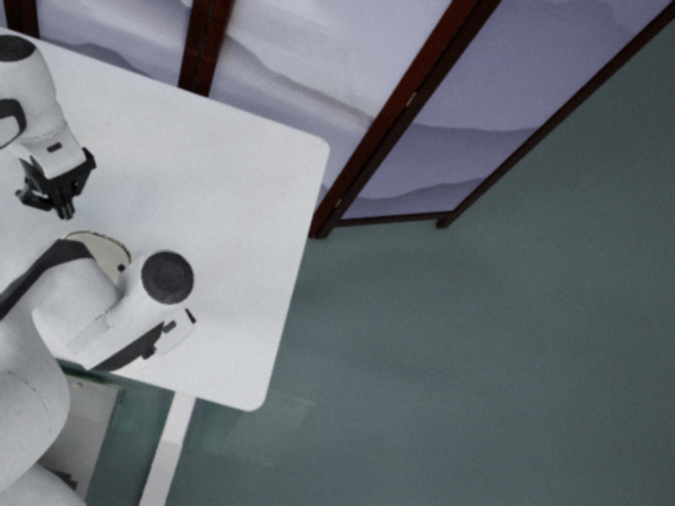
Find the difference in distance from the camera, point (319,367) versus point (153,62). Measure in cm. Write numbers in words.
=> thirty-nine centimetres
Distance of point (294,306) from the lens, in cm? Write numbers in words.
=> two hundred thirty-nine centimetres
Depth estimate for point (212,426), please. Measure in cm. Write numbers in words.
=> two hundred twenty centimetres
From the camera, how far is point (239,492), in cm? Write numbers in words.
=> two hundred sixteen centimetres
